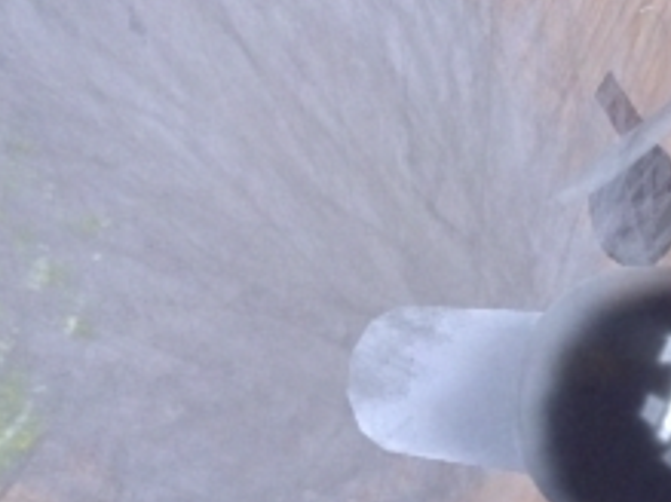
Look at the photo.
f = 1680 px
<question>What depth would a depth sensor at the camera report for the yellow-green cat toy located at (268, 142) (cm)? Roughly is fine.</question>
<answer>5 cm</answer>
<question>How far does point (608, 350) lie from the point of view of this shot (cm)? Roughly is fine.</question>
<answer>4 cm</answer>
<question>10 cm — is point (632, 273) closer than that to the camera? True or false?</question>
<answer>true</answer>
